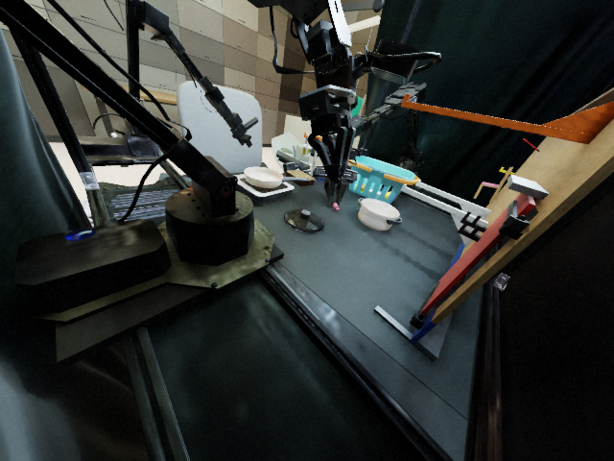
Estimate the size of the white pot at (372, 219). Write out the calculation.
Physical size ≈ 11.7 cm
Edge pixels: (358, 213), (399, 216)
Apparent size = √((399 - 358)² + (216 - 213)²) = 41 px
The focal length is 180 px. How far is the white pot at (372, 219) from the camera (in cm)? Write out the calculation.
Distance from the camera = focal length · physical size / apparent size = 180 · 11.7 / 41 = 51.4 cm
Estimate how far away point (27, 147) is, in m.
0.27
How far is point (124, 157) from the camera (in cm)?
53.6
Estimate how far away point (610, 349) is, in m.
0.17
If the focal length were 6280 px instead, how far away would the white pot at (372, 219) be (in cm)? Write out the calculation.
Distance from the camera = focal length · physical size / apparent size = 6280 · 11.7 / 41 = 1792.1 cm
